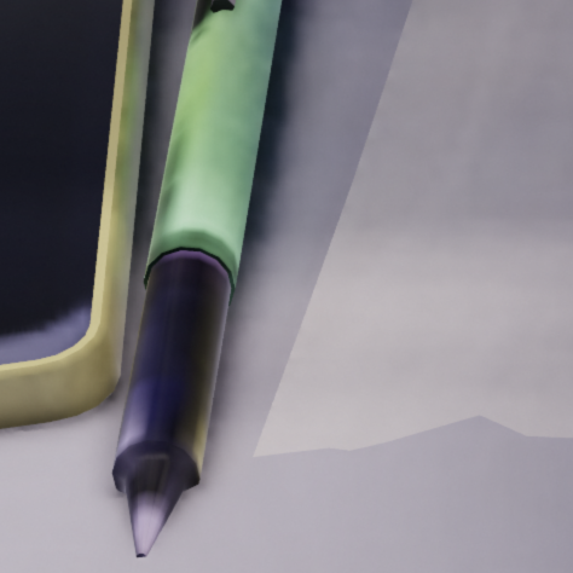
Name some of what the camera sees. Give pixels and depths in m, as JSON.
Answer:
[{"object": "pen", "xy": [203, 156], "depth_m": 0.608}]

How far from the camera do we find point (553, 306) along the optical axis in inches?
22.93

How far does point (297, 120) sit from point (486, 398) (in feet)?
0.251

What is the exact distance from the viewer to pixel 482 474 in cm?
55.3

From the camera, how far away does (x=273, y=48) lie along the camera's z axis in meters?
0.639

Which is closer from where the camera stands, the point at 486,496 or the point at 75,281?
the point at 486,496

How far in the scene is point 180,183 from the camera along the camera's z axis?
604 mm

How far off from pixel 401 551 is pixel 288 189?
0.293ft

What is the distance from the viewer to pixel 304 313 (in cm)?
59.4

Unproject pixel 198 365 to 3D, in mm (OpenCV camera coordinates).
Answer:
(-10, 9, 573)

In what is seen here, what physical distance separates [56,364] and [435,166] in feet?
0.207

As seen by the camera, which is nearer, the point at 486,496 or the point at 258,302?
the point at 486,496

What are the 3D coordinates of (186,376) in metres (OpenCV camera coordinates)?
(-0.011, 0.010, 0.571)

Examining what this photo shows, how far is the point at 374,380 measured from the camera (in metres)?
0.575

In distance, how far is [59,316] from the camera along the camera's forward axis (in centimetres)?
58.5

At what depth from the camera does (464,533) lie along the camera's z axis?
54.2 centimetres
